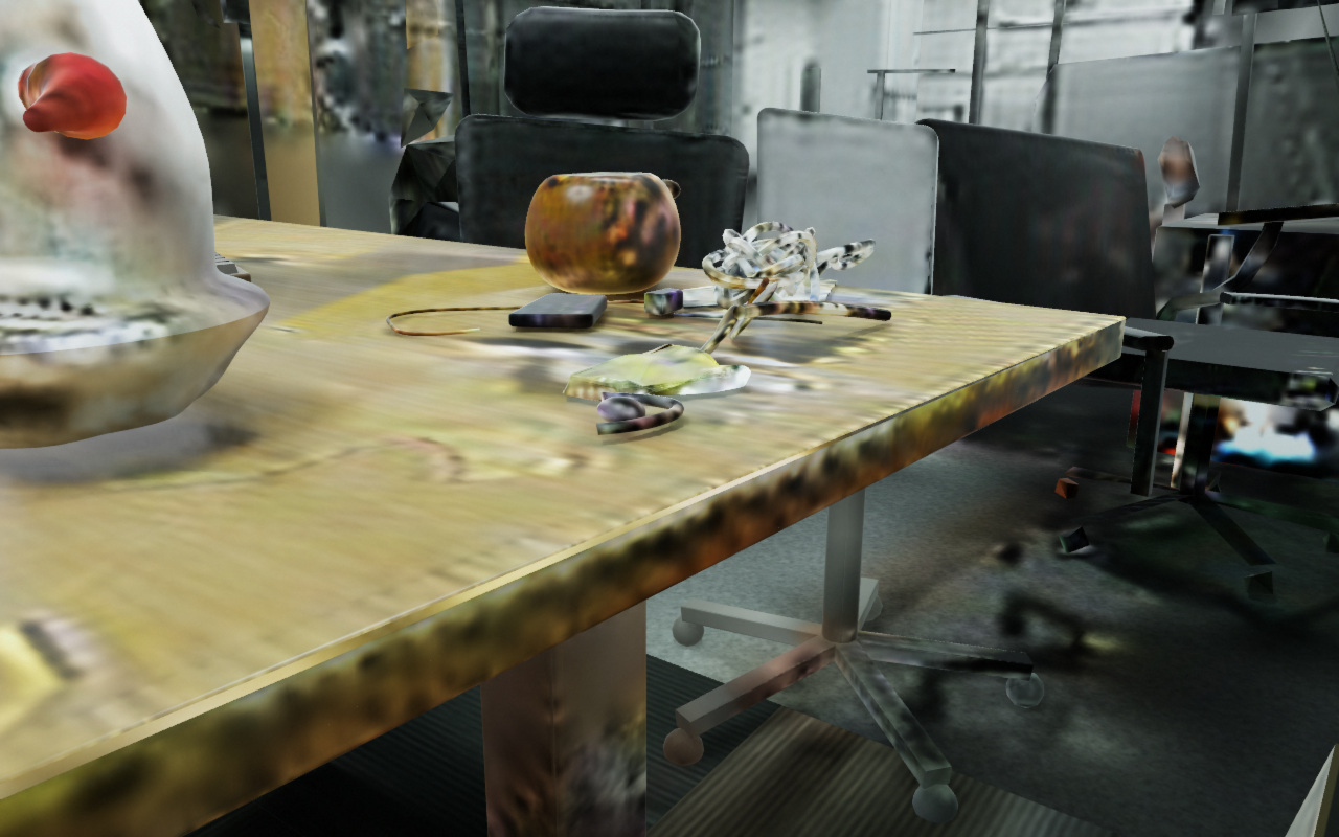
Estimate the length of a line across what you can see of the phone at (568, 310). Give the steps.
True size ≈ 5.7 cm
Endpoints: (515, 310), (604, 310)
Size in pixels = 604 - 515 = 89 px
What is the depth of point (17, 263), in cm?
30.1
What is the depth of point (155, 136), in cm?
32.7
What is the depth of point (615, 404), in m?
0.365
